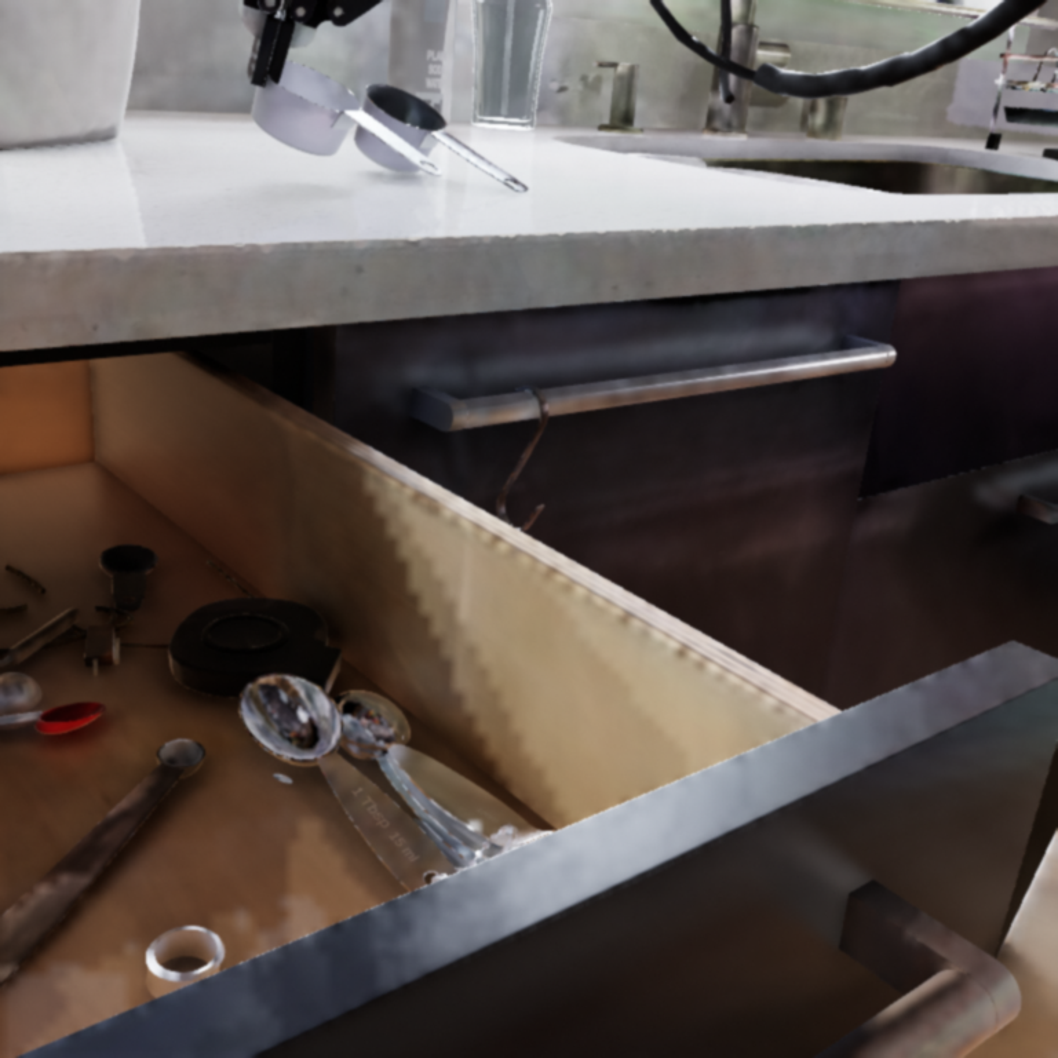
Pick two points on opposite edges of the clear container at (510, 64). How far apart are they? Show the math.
Actual span ≈ 6.5 cm
Edge pixels: (473, 64), (541, 64)
Span in pixels = 541 - 473 = 68 px
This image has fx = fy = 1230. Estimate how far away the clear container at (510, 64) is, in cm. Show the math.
Distance from the camera = focal length · actual span / span in pixels = 1230 · 6.5 / 68 = 117.6 cm
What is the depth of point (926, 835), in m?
0.27
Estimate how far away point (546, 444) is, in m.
0.64
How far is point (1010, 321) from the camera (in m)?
0.89
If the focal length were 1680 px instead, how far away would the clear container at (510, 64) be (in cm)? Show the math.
Distance from the camera = focal length · actual span / span in pixels = 1680 · 6.5 / 68 = 160.6 cm
